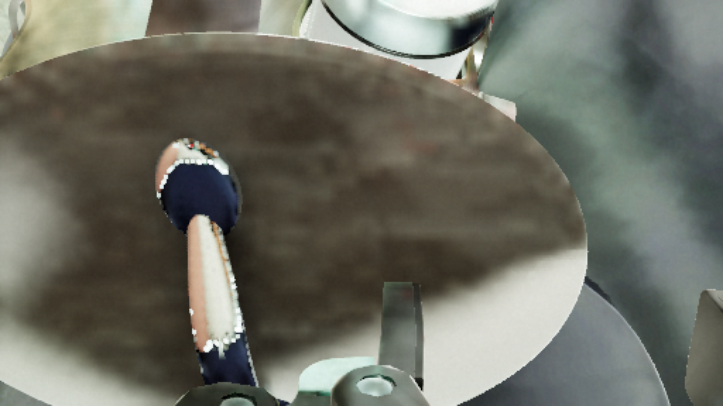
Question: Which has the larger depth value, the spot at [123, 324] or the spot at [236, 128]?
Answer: the spot at [123, 324]

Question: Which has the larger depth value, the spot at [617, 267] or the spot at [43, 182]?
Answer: the spot at [617, 267]

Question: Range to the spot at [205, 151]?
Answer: approx. 7.3 inches

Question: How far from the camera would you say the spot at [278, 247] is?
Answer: approx. 8.2 inches

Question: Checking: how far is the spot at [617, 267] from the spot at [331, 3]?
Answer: approx. 12.9 inches

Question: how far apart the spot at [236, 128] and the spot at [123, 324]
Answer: approx. 3.1 inches

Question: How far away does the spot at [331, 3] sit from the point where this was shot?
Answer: approx. 7.9 inches

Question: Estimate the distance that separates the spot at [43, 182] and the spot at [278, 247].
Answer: approx. 2.2 inches

